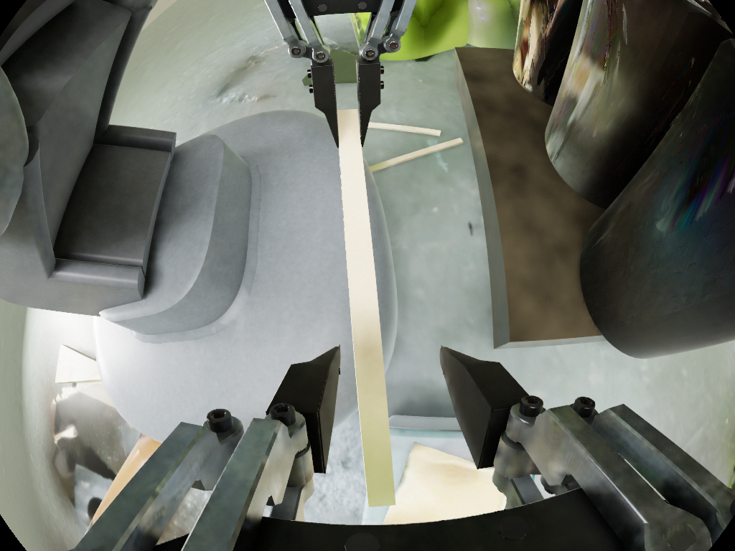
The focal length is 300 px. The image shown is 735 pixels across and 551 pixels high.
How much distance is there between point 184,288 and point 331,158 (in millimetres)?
233

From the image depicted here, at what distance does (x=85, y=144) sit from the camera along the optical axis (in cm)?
19.8

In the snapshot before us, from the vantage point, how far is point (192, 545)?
0.73 inches

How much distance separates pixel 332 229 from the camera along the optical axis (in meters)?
0.324

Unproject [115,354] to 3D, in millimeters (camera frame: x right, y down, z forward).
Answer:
(-381, 119, 333)

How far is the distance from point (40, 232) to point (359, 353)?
0.774 feet

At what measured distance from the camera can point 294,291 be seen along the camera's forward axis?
0.306m

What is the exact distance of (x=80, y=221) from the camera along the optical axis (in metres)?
0.207

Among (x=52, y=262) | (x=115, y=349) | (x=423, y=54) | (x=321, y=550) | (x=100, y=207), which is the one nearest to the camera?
(x=321, y=550)

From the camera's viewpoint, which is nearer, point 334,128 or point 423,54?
point 334,128

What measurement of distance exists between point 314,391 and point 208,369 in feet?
0.943

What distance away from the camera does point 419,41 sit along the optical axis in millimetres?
724

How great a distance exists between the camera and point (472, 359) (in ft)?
0.306

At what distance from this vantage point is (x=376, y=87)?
15.0 centimetres

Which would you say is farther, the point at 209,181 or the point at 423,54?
the point at 423,54

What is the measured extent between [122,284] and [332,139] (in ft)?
1.020

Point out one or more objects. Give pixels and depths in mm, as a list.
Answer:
- pale wooden slat (370,361): 149 mm

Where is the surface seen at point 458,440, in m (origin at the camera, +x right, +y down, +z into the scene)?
(0.110, 0.199, 0.317)
